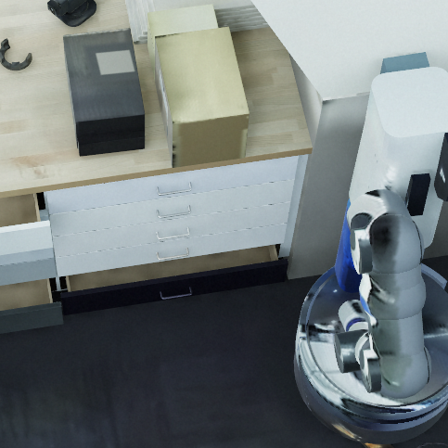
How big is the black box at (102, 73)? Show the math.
Physical span ~ 36.5 cm
Edge pixels: (96, 31), (114, 152)
Apparent span = sqrt((114 - 96)**2 + (152 - 31)**2) = 122 px
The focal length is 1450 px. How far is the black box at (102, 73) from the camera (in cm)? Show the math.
Distance = focal length * physical span / apparent span = 1450 * 36.5 / 122 = 433.8 cm
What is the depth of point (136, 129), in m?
4.244
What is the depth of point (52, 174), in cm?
425.2
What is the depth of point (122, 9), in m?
4.529
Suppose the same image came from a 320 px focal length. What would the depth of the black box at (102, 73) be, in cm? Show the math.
Distance = focal length * physical span / apparent span = 320 * 36.5 / 122 = 95.7 cm
